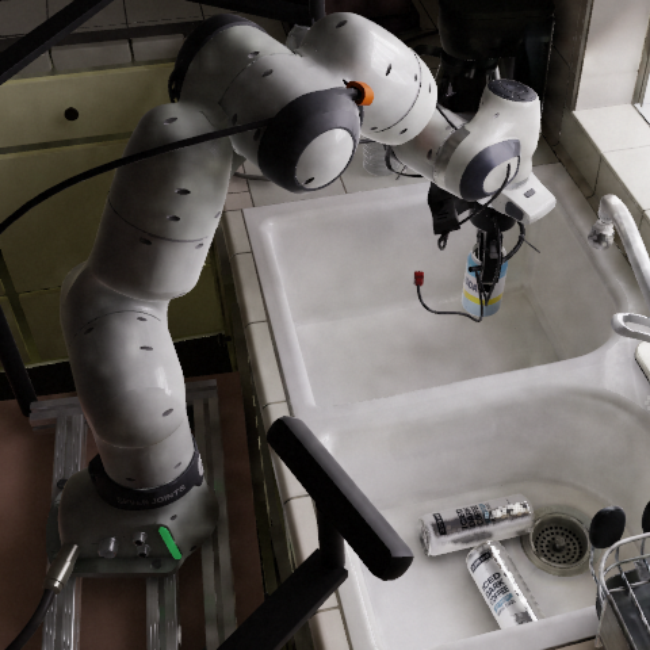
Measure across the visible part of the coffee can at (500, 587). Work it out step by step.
Physical size ≈ 5.5 cm
Opposite edges: (485, 597), (521, 576)
Apparent size = sqrt((521 - 485)^2 + (597 - 576)^2) = 42 px
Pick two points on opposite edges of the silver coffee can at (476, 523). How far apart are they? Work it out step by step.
Physical size ≈ 16.3 cm
Opposite edges: (419, 537), (533, 510)
Apparent size = sqrt((533 - 419)^2 + (537 - 510)^2) = 117 px
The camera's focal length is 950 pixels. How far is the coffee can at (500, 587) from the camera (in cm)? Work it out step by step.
Depth = focal length * physical size / apparent size = 950 * 5.5 / 42 = 124.4 cm
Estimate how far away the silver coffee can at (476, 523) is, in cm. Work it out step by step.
Depth = focal length * physical size / apparent size = 950 * 16.3 / 117 = 132.4 cm
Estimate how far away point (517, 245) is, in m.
1.49
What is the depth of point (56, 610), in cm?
120.6
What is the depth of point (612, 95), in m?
1.61
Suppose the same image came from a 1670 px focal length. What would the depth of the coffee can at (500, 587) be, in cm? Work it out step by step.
Depth = focal length * physical size / apparent size = 1670 * 5.5 / 42 = 218.7 cm
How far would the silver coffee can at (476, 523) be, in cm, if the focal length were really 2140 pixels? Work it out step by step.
Depth = focal length * physical size / apparent size = 2140 * 16.3 / 117 = 298.1 cm
